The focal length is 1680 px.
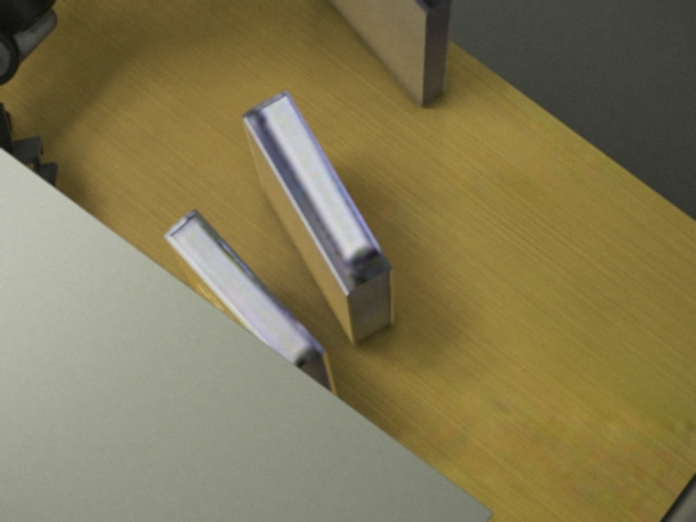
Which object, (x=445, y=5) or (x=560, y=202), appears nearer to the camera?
(x=445, y=5)

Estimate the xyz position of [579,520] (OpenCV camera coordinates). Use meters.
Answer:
(0.219, 0.246, 1.590)

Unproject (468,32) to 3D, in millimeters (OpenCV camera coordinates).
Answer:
(178, -339, 2483)

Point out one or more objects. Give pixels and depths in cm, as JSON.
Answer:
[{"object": "thick book", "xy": [352, 261], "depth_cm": 140.2}]

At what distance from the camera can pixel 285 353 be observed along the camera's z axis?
4.489ft

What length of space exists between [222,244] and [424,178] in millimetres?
343

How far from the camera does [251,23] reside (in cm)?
171.1

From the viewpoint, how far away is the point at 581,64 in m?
2.47

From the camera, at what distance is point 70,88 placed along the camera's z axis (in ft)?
5.58

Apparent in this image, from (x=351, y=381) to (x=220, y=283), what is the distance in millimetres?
284

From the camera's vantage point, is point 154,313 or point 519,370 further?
point 519,370

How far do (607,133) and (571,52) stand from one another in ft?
0.44

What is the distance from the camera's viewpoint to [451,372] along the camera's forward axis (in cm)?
162.5

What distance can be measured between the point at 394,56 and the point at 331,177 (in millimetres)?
259

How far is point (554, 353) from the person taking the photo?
1626mm

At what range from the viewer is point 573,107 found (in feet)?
8.05

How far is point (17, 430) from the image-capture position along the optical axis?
696 millimetres

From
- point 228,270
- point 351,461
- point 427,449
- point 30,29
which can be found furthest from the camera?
point 427,449
